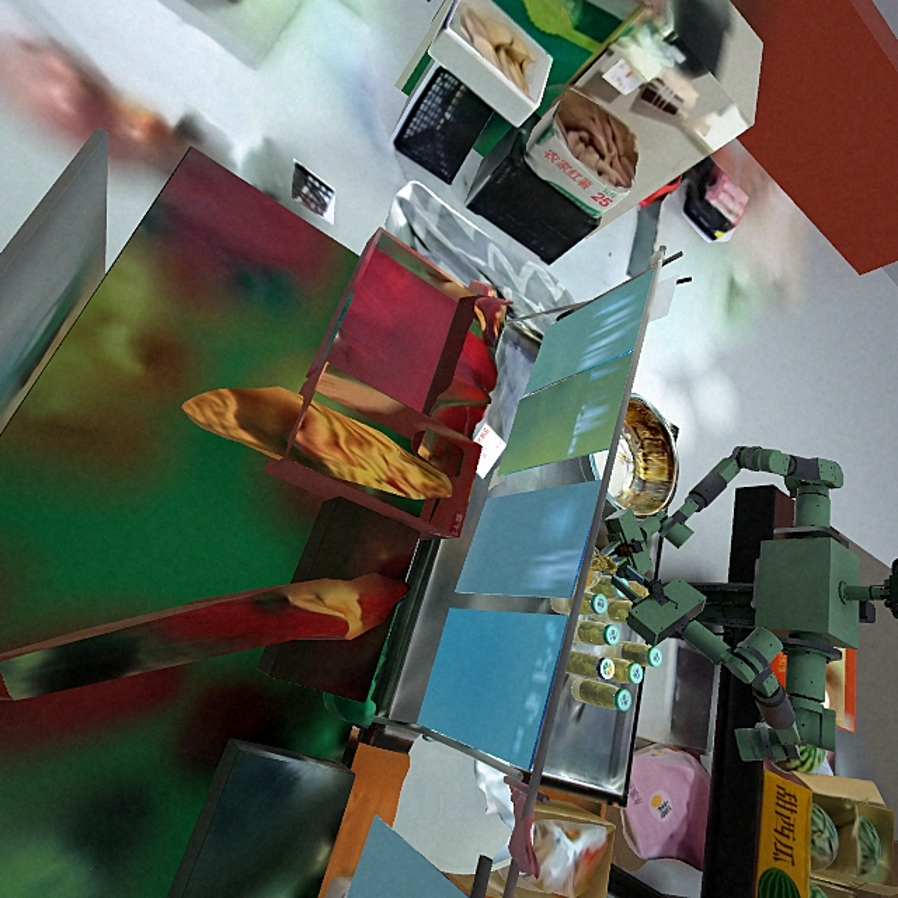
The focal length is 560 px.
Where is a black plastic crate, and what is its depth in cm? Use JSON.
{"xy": [538, 220], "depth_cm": 267.7}
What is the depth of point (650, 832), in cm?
215.7
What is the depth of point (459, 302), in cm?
155.2
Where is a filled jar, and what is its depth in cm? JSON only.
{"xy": [594, 693], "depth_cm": 147.9}
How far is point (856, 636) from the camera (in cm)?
155.3
